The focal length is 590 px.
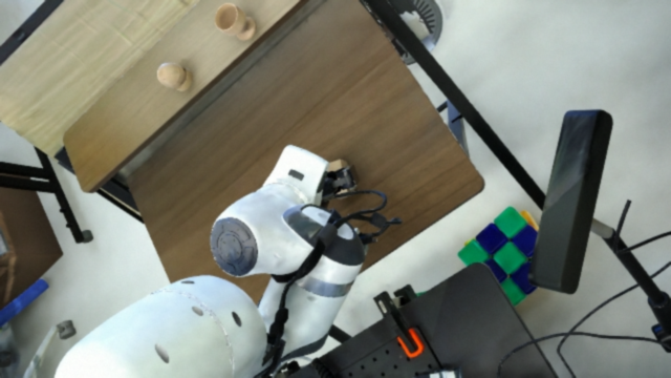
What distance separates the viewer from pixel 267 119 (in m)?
1.130

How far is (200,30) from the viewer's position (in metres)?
1.057

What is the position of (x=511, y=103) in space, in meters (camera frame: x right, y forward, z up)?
(0.480, 1.624, 0.234)

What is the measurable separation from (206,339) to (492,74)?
4.528 feet

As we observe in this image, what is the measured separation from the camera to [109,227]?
225.3cm

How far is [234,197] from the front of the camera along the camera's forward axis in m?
1.148

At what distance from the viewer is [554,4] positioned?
5.251ft

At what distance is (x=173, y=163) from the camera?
4.023 ft

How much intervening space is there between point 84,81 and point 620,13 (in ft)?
4.250

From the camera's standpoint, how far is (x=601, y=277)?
58.19 inches

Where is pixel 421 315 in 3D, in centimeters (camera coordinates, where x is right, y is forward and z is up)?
(13.6, 93.2, -19.8)

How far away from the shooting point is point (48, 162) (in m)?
2.351

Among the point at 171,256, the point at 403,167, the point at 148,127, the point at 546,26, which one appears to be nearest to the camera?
the point at 403,167

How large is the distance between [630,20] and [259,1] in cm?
102.1

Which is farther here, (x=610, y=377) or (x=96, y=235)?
(x=96, y=235)

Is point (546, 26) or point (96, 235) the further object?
point (96, 235)

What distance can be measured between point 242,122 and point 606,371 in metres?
1.061
